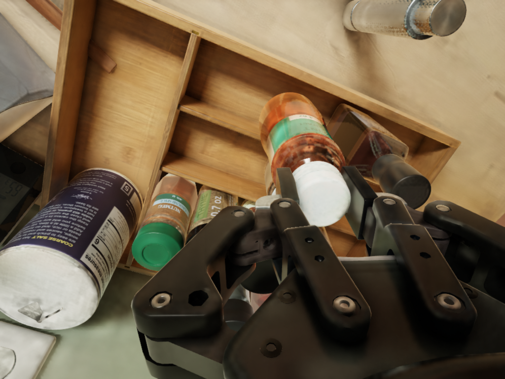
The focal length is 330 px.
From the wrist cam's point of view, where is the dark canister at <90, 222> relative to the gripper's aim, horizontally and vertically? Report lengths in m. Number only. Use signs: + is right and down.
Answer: (-0.170, 0.075)
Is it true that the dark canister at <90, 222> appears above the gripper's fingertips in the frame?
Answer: No
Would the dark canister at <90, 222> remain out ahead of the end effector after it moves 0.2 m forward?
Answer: No
